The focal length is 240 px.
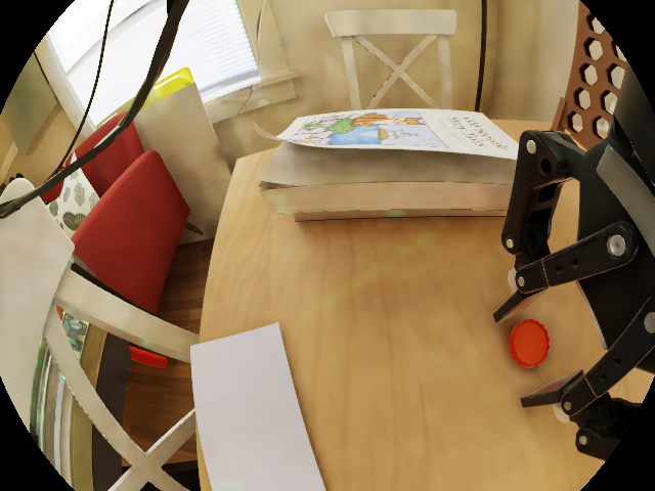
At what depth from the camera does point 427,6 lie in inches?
20.94

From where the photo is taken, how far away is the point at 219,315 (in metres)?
0.163

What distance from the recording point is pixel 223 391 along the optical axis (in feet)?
0.416

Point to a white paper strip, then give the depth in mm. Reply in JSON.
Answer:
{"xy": [228, 395], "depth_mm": 125}

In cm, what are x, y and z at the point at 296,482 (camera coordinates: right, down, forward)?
(-1.7, 13.1, 8.8)

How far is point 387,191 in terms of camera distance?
0.149 meters

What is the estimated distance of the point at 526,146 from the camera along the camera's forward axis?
66mm

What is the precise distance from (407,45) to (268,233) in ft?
3.185

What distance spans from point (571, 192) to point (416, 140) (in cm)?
21.6

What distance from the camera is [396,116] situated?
0.196 metres

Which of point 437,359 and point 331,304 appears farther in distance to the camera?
point 331,304

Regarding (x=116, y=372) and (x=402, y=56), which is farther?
(x=402, y=56)

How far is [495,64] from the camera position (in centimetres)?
67.5

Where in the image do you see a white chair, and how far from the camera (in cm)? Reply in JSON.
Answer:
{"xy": [336, 23], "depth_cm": 52.5}

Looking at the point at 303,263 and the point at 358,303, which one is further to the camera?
the point at 303,263

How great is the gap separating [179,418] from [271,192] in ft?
3.663

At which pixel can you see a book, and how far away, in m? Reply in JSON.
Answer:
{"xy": [393, 175], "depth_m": 0.144}

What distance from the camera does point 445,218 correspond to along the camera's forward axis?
0.588 ft

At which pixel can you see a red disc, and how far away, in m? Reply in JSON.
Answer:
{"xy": [532, 347], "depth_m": 0.103}

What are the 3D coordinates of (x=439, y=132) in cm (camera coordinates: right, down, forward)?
(8.5, -8.5, 15.6)

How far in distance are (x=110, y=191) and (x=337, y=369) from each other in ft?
2.853
